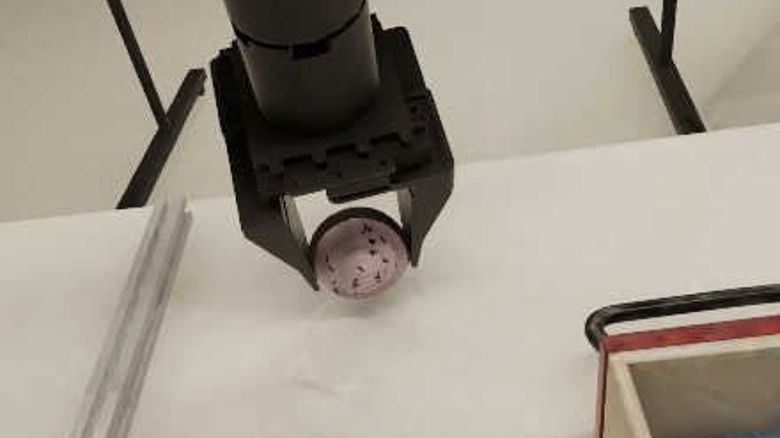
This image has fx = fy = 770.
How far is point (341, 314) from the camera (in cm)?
44.4
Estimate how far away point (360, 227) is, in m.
0.40
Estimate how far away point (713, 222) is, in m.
0.45
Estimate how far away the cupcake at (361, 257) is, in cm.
41.8
